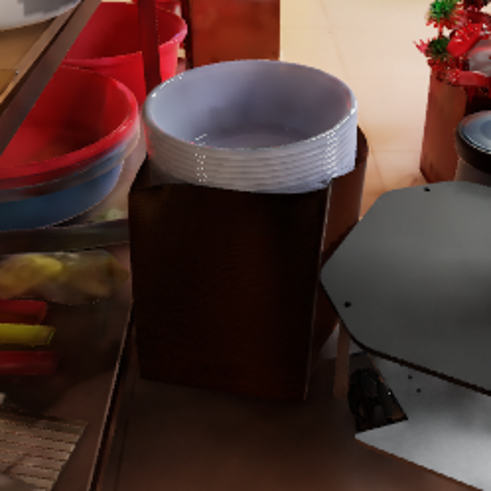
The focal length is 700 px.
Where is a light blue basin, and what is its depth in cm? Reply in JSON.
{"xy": [241, 123], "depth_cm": 137.3}
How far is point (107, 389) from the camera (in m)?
1.133
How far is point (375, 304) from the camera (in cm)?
103.9
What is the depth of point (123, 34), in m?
2.292
